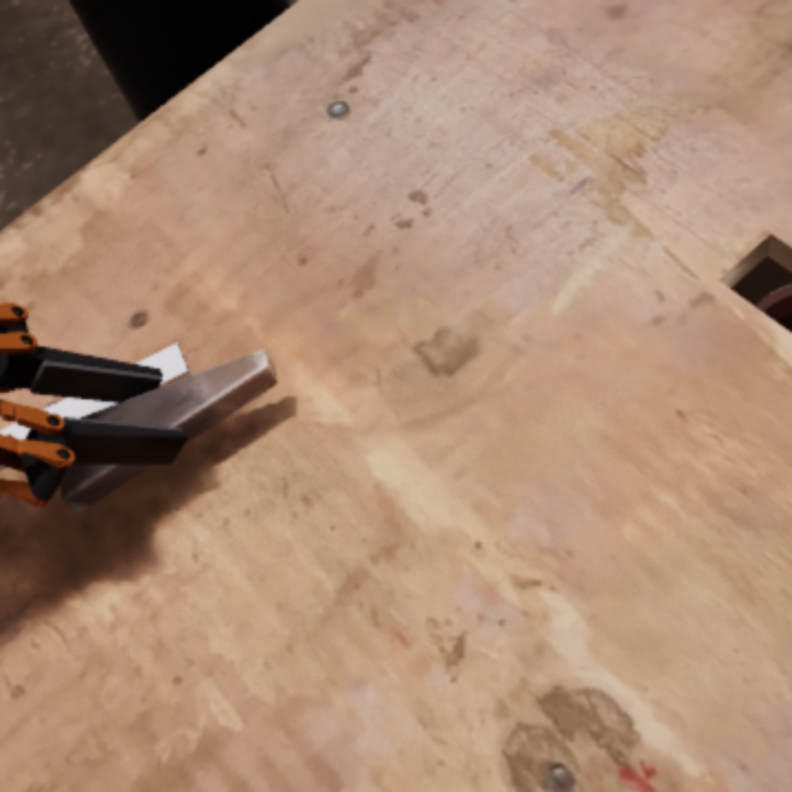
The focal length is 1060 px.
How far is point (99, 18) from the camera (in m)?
0.771
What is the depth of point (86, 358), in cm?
51.3
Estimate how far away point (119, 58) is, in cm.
80.5
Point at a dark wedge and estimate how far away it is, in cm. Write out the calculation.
Location: (185, 400)
Opposite edges: (173, 382), (194, 438)
Size in pixels = sqrt((194 - 173)**2 + (438 - 382)**2) = 60 px
Actual size ~ 3.0 cm
Depth = focal length * actual size / size in pixels = 1060 * 3.0 / 60 = 53.0 cm
